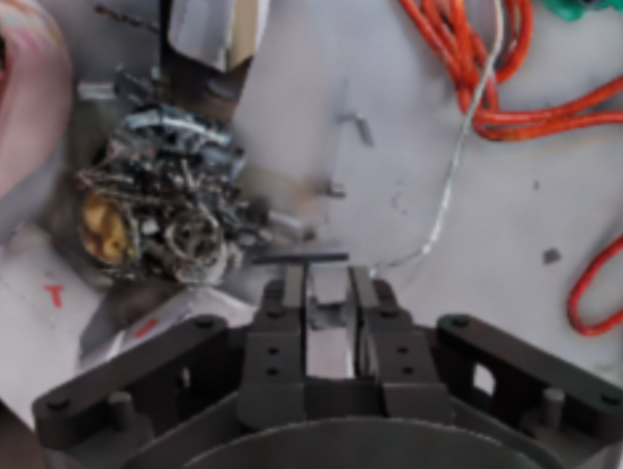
- Looking at this photo, what's the depth of the point at (493, 347)? Roughly is fine.
- About 14 centimetres
- For this image, determine the depth of the point at (477, 451). Roughly is fine.
- About 7 centimetres
- Who's closer to the camera, the point at (19, 251) or the point at (307, 414)?
- The point at (307, 414)
- The point at (118, 227) and the point at (105, 446): which one is nearer to the camera?
- The point at (105, 446)
- Is it more than 16 centimetres from the camera to the point at (107, 251)?
- Yes
- How far does the point at (477, 451) sit from the point at (105, 446)? Roughly is fine.
- About 8 centimetres
